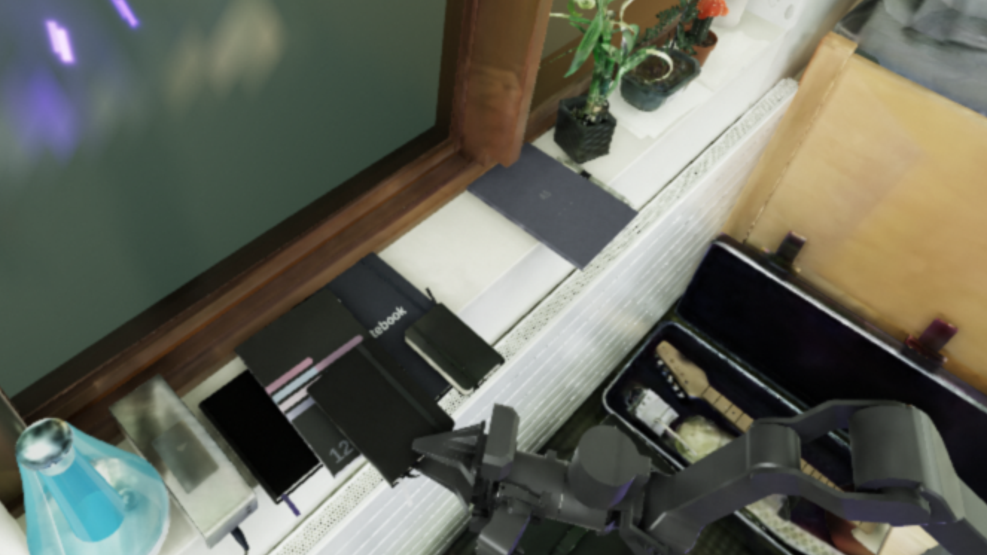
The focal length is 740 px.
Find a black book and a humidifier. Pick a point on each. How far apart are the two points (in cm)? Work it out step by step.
Black book: pixel (371, 383), depth ≈ 82.5 cm
Humidifier: pixel (73, 476), depth ≈ 59.0 cm
Difference across the image ≈ 21.7 cm
Depth difference = 82.5 - 59.0 = 23.5 cm
Distance = √(difference across the image² + depth difference²) = √(21.7² + 23.5²) = 32.0 cm
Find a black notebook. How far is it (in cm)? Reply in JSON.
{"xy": [308, 334], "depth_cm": 87.9}
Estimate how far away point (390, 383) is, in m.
0.82
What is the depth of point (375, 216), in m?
1.05
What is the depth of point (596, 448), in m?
0.69
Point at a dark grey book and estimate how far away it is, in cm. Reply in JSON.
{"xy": [573, 212], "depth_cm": 106.4}
